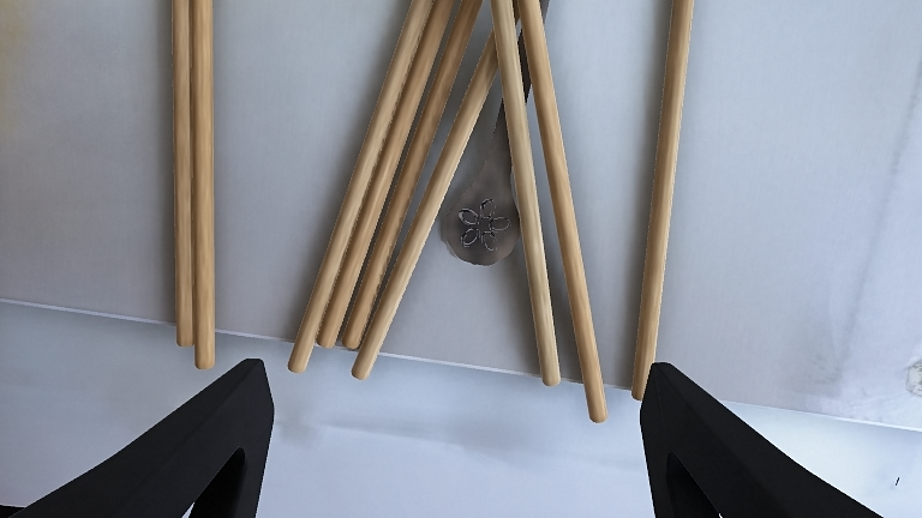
Distance from the fingertips to the chopstick at (527, 16): 13 centimetres.
Along the tool axis, the fork sits beyond the tool tip by 11 centimetres.
The gap between the jaw tips and the spot at pixel (449, 321) is about 12 centimetres.
The distance separating the spot at pixel (251, 148) from the fingertips is 15 centimetres.
